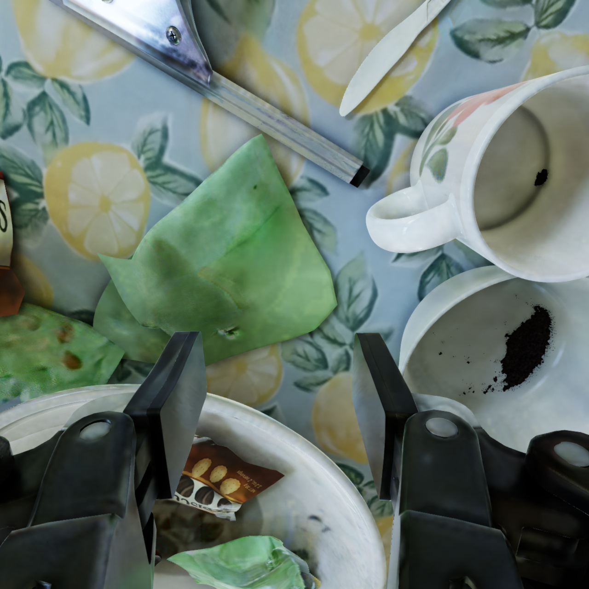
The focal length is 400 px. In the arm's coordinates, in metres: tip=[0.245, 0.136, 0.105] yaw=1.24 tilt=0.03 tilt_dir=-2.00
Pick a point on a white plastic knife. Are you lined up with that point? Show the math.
White plastic knife: at (367, 76)
Spot straight below the gripper: (295, 233)
Error right in the image ≈ 0.040 m
Error up in the image ≈ 0.092 m
Image right, in the arm's axes = (cos(yaw), sin(yaw)) = (cos(1.24), sin(1.24)) = (0.325, 0.946)
Image up, in the arm's axes = (-sin(yaw), cos(yaw)) = (-0.946, 0.325)
Move = error right × image right + error up × image up = 0.040 × (0.325, 0.946) + 0.092 × (-0.946, 0.325) = (-0.074, 0.068) m
Target = tip + move = (0.245, 0.136) + (-0.074, 0.068) = (0.171, 0.204) m
Distance to move = √((-0.074)² + 0.068²) = 0.100 m
Lined up (within 0.02 m)? 0.100 ≥ 0.02, so no
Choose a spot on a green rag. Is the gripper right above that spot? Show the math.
Green rag: at (236, 246)
Spot straight below the gripper: (295, 233)
Error right in the image ≈ -0.037 m
Error up in the image ≈ -0.004 m
Image right, in the arm's axes = (cos(yaw), sin(yaw)) = (cos(1.24), sin(1.24)) = (0.325, 0.946)
Image up, in the arm's axes = (-sin(yaw), cos(yaw)) = (-0.946, 0.325)
Move = error right × image right + error up × image up = -0.037 × (0.325, 0.946) + (-0.004) × (-0.946, 0.325) = (-0.008, -0.036) m
Target = tip + move = (0.245, 0.136) + (-0.008, -0.036) = (0.237, 0.100) m
Distance to move = √((-0.008)² + (-0.036)²) = 0.037 m
Lined up (within 0.02 m)? 0.037 ≥ 0.02, so no
